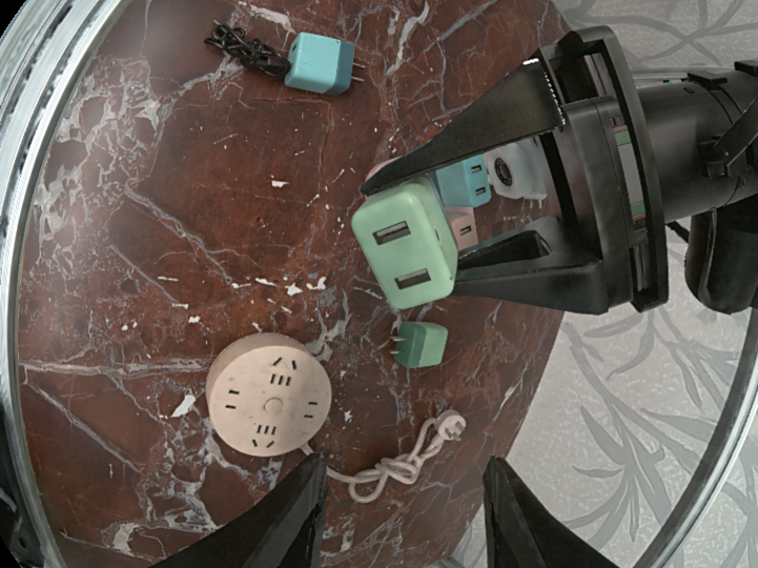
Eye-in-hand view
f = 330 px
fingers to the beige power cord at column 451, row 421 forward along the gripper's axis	225 mm.
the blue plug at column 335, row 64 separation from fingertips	249 mm.
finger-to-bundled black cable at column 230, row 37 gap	270 mm.
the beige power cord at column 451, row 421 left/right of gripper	Right.
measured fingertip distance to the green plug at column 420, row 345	217 mm.
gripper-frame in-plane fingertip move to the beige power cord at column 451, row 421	Right 47 mm, then down 198 mm.
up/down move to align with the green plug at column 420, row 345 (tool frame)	Down 76 mm.
